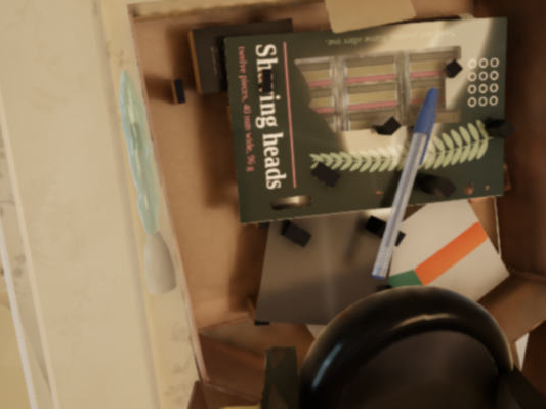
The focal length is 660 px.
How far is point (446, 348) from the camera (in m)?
0.138
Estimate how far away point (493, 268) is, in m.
0.544
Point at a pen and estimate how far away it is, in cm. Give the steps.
Pixel: (401, 203)
Edge pixels: (378, 278), (435, 88)
Size in pixels = √((435 − 378)² + (278 − 88)²) = 198 px
True size ≈ 14.0 cm
Distance from the camera = focal length × true size ÷ size in pixels = 660 × 14.0 ÷ 198 = 46.7 cm
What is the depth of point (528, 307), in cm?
50.9
